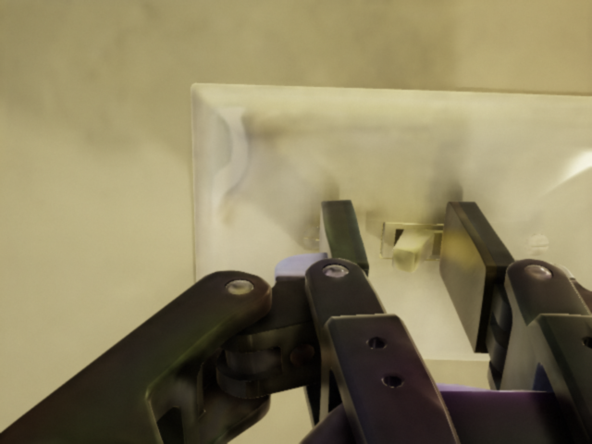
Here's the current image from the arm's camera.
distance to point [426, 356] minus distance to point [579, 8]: 3.4 centimetres
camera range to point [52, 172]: 17.2 centimetres
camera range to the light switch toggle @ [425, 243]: 16.6 centimetres
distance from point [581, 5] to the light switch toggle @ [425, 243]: 6.9 centimetres
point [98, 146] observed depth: 16.9 centimetres
